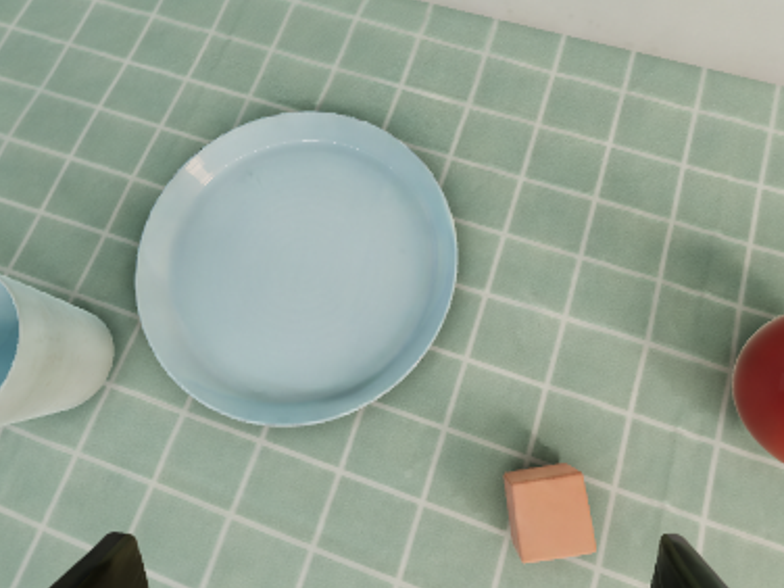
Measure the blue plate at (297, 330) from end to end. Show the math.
Real span ≈ 18.2 cm
Endpoints: (136, 268), (456, 268)
Span in pixels = 456 - 136 = 320 px
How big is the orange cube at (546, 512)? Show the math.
Real span ≈ 3.9 cm
Endpoints: (508, 519), (588, 506)
Span in pixels = sqrt((588 - 508)^2 + (519 - 506)^2) = 81 px
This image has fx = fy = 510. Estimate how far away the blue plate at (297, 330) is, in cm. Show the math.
Distance from the camera = focal length * real span / span in pixels = 510 * 18.2 / 320 = 29.0 cm
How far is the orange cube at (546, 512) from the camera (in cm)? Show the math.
Distance from the camera = focal length * real span / span in pixels = 510 * 3.9 / 81 = 24.6 cm
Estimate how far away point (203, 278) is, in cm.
30.0
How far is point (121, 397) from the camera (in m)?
0.287
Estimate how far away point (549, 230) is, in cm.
30.8
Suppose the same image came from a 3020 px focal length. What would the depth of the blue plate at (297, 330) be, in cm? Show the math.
Distance from the camera = focal length * real span / span in pixels = 3020 * 18.2 / 320 = 171.8 cm
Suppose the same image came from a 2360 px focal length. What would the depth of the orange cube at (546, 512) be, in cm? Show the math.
Distance from the camera = focal length * real span / span in pixels = 2360 * 3.9 / 81 = 113.6 cm
